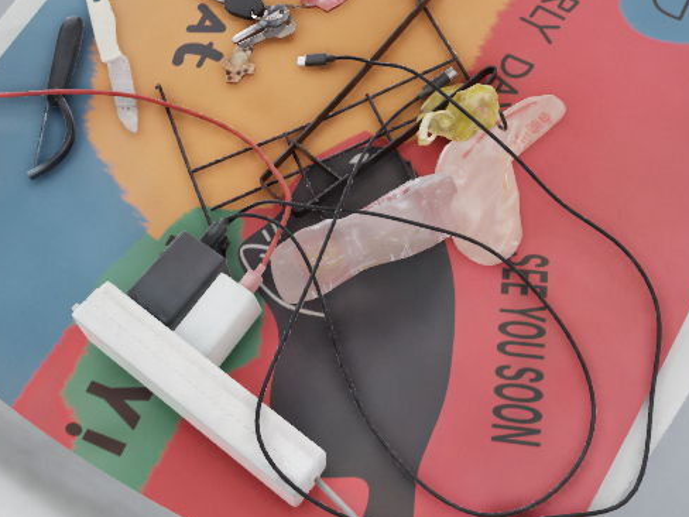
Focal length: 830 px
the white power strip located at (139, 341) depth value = 524 mm
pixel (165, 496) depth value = 548 mm
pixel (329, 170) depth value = 612 mm
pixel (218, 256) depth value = 563 mm
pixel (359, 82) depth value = 654 mm
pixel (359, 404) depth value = 551 mm
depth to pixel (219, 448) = 556 mm
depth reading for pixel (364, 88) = 652 mm
